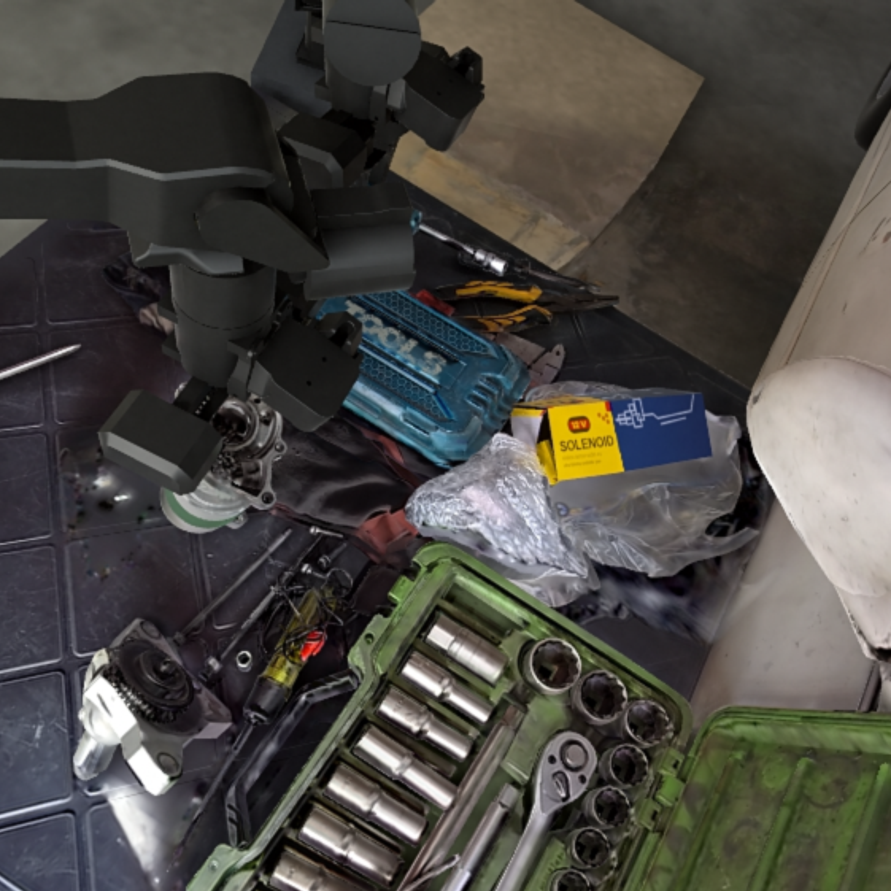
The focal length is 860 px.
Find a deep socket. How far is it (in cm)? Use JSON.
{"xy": [420, 721], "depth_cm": 63.6}
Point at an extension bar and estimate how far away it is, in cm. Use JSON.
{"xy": [497, 821], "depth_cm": 62.1}
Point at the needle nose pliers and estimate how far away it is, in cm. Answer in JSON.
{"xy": [536, 318], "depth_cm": 86.9}
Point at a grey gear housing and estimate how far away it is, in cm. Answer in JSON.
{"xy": [119, 678], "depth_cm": 57.1}
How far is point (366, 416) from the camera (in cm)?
74.9
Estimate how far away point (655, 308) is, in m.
1.807
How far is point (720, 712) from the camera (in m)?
0.671
